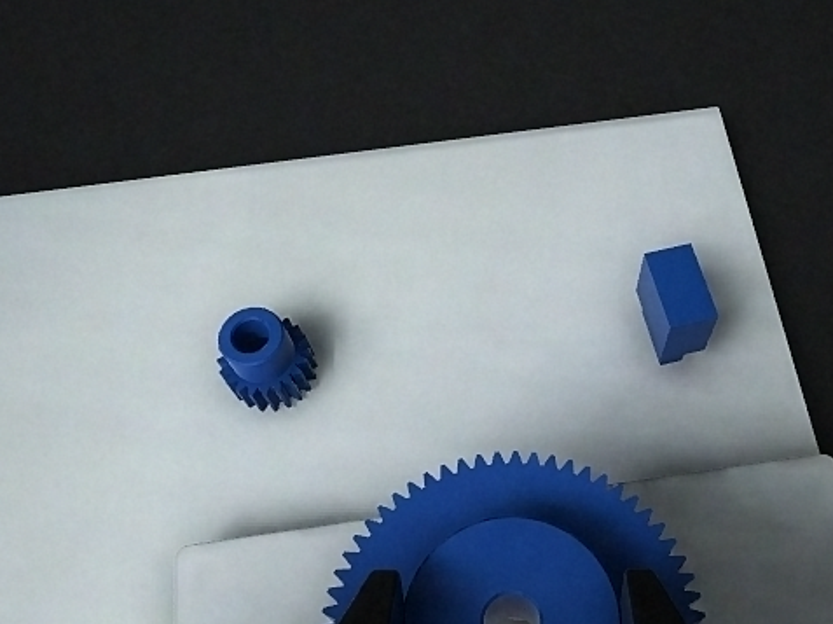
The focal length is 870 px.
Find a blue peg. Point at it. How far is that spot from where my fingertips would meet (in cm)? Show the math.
Where the fingertips would meet: pixel (502, 588), depth ~ 13.2 cm
Blue peg: pixel (667, 320), depth ~ 19.9 cm
Ahead = object depth - fingertip depth = 19.9 - 13.2 = 6.7 cm
Right of the fingertips ~ 3.7 cm
Down from the fingertips ~ -4.8 cm
Straight-line distance = sqrt(ahead**2 + right**2 + down**2) = sqrt(6.7**2 + 3.7**2 + (-4.8)**2) = 9.0 cm
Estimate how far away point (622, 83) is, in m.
0.265
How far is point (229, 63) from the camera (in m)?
0.270
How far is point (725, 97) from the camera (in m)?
0.262
